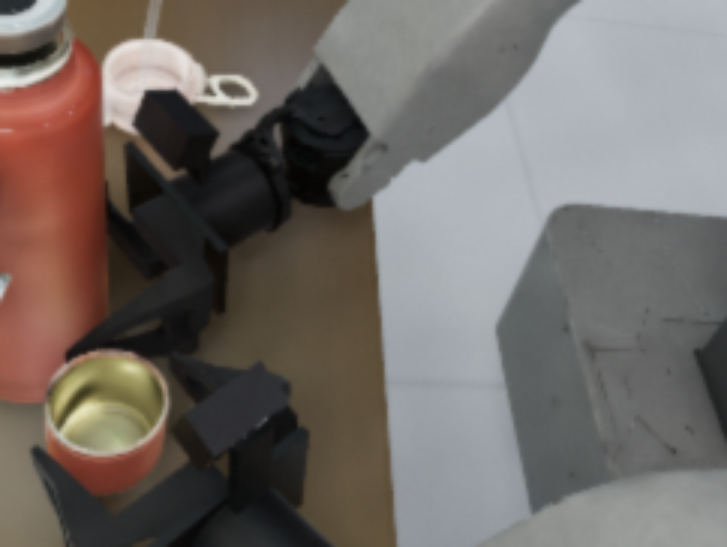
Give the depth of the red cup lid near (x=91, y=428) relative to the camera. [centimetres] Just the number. 57
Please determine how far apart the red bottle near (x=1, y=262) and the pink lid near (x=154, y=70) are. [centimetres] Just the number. 30
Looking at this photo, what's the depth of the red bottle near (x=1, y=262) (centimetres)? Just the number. 47
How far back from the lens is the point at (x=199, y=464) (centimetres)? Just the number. 42
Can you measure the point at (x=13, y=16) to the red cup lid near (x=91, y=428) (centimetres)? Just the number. 26
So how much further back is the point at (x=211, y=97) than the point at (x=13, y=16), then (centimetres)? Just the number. 35
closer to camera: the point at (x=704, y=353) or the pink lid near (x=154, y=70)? pink lid near (x=154, y=70)
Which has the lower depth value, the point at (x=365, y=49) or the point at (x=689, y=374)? point at (x=365, y=49)
